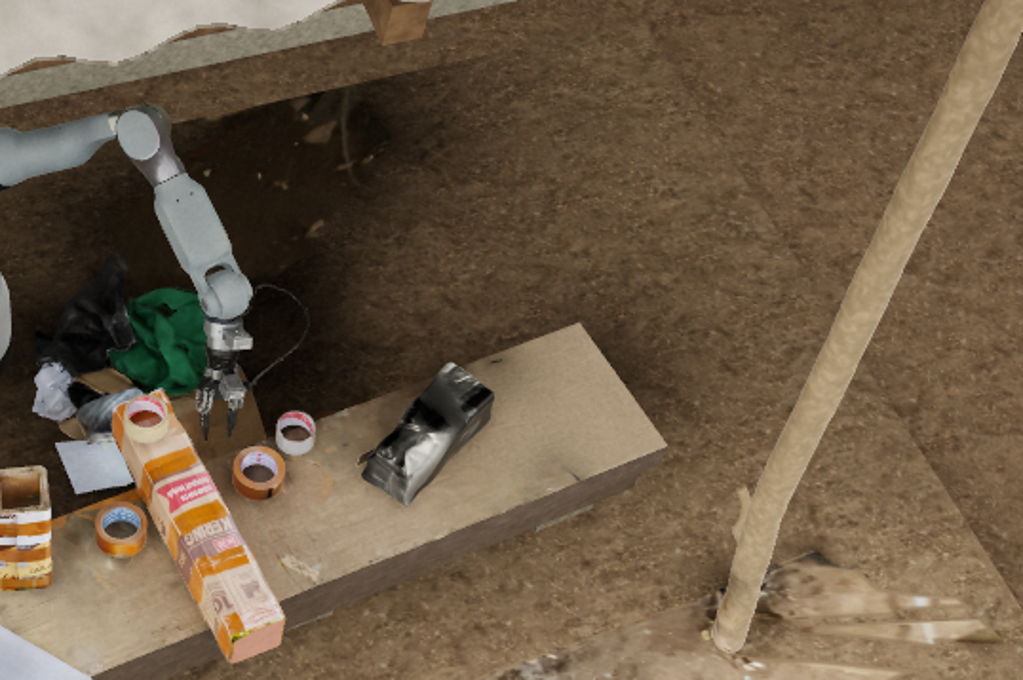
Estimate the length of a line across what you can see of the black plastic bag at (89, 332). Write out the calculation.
Real size: about 17.0 cm
Edges: (61, 317), (123, 351)
Size in the image = sqrt((123 - 61)^2 + (351 - 317)^2) = 71 px
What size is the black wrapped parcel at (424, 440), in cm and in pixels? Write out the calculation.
Real size: about 31.1 cm
Edges: (382, 489), (478, 380)
Size in the image = sqrt((478 - 382)^2 + (489 - 380)^2) = 145 px
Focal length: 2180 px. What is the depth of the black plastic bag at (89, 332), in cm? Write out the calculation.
Distance from the camera = focal length * real size / size in the image = 2180 * 17.0 / 71 = 522.0 cm
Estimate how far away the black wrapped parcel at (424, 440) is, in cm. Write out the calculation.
Distance from the camera = focal length * real size / size in the image = 2180 * 31.1 / 145 = 467.6 cm
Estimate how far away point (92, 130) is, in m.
4.238
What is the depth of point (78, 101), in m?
5.451
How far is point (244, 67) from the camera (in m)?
5.567
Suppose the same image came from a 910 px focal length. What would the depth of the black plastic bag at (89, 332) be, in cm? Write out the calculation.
Distance from the camera = focal length * real size / size in the image = 910 * 17.0 / 71 = 217.9 cm
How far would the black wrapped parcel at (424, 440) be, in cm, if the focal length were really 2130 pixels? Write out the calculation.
Distance from the camera = focal length * real size / size in the image = 2130 * 31.1 / 145 = 456.8 cm
